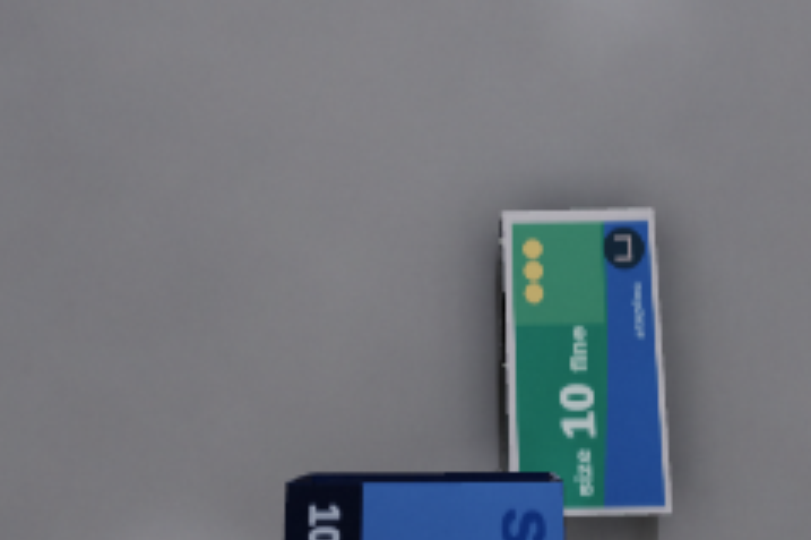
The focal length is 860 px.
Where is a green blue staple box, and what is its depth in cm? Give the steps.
Position in the image: (585, 286)
Edges: (580, 210), (589, 515)
Apparent size = sqrt((589 - 580)^2 + (515 - 210)^2) = 305 px
Actual size: about 5.2 cm
Depth = focal length * actual size / apparent size = 860 * 5.2 / 305 = 14.7 cm
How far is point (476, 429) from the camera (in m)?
0.16
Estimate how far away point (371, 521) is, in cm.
8.7
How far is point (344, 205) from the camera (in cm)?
16.9
